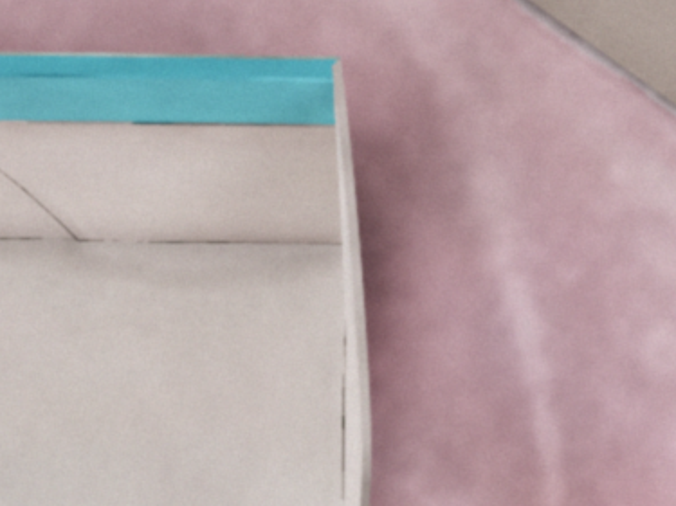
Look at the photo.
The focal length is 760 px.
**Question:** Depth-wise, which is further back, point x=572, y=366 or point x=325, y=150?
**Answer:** point x=572, y=366

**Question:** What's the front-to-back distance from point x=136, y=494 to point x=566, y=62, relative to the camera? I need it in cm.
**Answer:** 4.4cm

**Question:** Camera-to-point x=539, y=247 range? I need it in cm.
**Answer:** 25.4cm

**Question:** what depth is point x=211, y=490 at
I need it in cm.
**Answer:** 20.4cm

